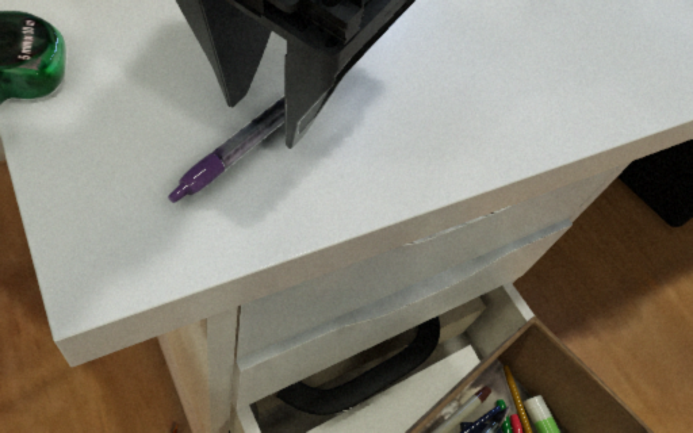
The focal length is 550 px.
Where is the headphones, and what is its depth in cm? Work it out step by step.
Position in the image: (395, 368)
Edge pixels: (294, 408), (438, 340)
Span in pixels = sqrt((438 - 294)^2 + (408 - 340)^2) = 159 px
Real span ≈ 16.6 cm
Depth = focal length * real span / span in pixels = 550 * 16.6 / 159 = 57.4 cm
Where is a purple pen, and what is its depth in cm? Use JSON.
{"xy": [202, 172], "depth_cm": 25.0}
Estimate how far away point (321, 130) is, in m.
0.293
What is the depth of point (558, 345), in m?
0.464
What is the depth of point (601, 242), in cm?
126.8
